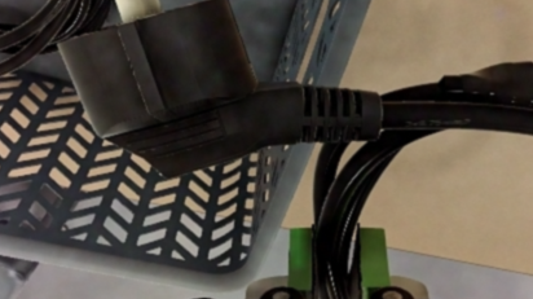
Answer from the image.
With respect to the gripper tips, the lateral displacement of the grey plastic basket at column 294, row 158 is 1.6 cm left.
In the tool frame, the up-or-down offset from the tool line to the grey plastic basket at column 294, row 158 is 1.8 cm up.
